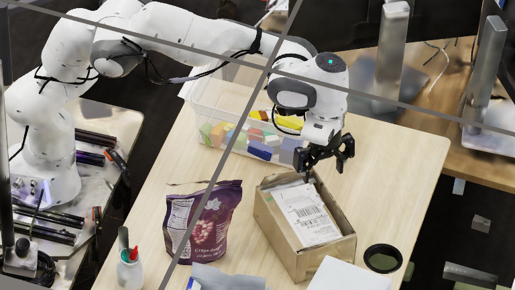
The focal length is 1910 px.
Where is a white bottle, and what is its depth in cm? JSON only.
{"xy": [127, 272], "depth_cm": 441.3}
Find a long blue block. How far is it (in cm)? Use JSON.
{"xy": [267, 156], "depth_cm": 475.1}
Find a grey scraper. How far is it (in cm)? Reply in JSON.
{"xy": [125, 235], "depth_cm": 441.3}
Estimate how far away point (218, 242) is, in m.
4.507
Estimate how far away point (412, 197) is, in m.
4.719
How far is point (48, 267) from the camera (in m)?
4.538
